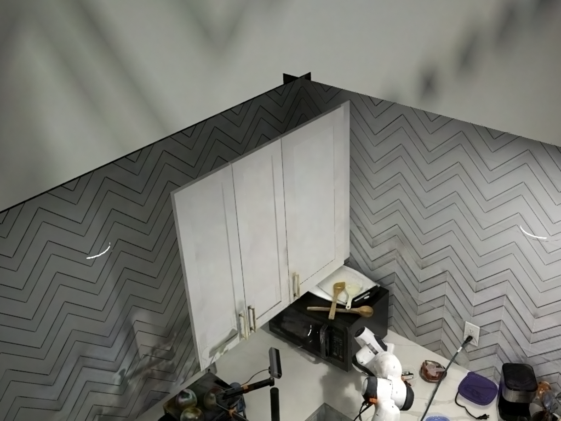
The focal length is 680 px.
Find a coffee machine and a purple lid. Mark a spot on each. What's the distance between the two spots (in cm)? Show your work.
Coffee machine: pixel (509, 397), depth ≈ 306.1 cm
Purple lid: pixel (478, 391), depth ≈ 329.2 cm
Gap across the image ≈ 7.9 cm
Depth gap = 329.2 - 306.1 = 23.1 cm
Total distance = √(gap across the image² + depth gap²) = √(7.9² + 23.1²) = 24.4 cm
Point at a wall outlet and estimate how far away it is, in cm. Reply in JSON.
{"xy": [473, 330], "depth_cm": 333.8}
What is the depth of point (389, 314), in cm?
372.2
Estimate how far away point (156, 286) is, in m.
3.135
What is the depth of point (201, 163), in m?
3.096
